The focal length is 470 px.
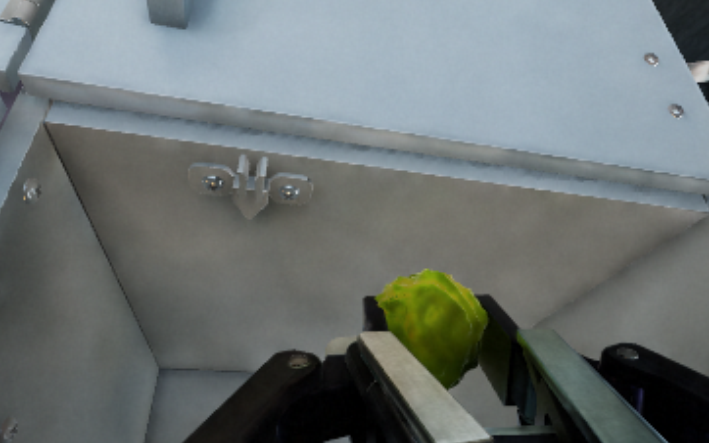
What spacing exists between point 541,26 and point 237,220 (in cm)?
15.3

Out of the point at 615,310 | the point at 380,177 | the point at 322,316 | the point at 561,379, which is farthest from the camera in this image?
the point at 322,316

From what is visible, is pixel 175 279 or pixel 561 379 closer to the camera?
pixel 561 379

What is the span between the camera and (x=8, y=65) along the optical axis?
0.444 ft

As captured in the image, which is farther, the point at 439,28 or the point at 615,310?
the point at 615,310

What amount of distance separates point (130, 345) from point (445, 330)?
0.660 feet

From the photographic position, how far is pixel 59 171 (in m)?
0.15

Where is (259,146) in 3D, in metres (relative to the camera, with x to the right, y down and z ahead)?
(-0.030, -0.024, 0.152)

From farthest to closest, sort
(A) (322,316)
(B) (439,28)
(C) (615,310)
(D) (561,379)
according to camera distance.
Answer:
(A) (322,316), (C) (615,310), (B) (439,28), (D) (561,379)

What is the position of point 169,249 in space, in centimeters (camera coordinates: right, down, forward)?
(-8.0, 1.3, 20.5)

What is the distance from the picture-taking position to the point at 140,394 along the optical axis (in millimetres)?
306

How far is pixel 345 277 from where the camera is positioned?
0.23m

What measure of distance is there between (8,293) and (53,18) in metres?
0.08

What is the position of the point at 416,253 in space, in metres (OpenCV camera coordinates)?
(0.028, 0.015, 0.210)

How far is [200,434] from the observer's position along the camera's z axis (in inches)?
3.57

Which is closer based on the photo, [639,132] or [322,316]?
[639,132]

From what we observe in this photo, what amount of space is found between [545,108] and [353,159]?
0.252 ft

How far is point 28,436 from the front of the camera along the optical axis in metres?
0.15

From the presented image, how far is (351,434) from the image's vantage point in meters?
0.12

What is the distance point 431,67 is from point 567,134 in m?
0.06

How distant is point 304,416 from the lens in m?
0.11

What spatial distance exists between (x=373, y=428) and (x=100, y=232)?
0.15m

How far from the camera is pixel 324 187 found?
0.17 metres
